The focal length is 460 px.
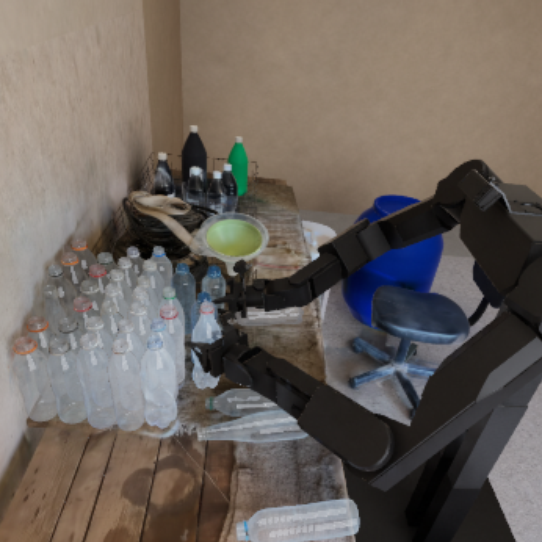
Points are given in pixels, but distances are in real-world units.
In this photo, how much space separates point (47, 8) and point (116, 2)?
0.650m

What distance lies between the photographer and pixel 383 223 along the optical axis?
47.48 inches

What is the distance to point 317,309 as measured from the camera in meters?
1.403

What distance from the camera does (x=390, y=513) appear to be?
140.3 cm

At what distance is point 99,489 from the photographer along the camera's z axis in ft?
2.792

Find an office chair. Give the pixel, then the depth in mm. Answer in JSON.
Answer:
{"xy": [444, 315], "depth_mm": 2023}

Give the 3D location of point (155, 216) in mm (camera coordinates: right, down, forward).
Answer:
(-322, -149, 1344)

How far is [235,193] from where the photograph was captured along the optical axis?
1.836 meters

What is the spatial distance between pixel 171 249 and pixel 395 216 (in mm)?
659

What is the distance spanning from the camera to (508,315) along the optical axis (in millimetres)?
657

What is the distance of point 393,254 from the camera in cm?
228.4

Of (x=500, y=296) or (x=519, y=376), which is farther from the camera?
(x=500, y=296)

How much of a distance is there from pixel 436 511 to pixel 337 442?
0.724 meters

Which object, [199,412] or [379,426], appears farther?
[199,412]

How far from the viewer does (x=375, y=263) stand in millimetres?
2345

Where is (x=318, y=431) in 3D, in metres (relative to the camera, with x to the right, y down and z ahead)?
(0.077, 0.256, 0.713)

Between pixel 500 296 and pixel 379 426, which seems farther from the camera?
pixel 500 296

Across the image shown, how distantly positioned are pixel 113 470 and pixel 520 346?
2.500 ft
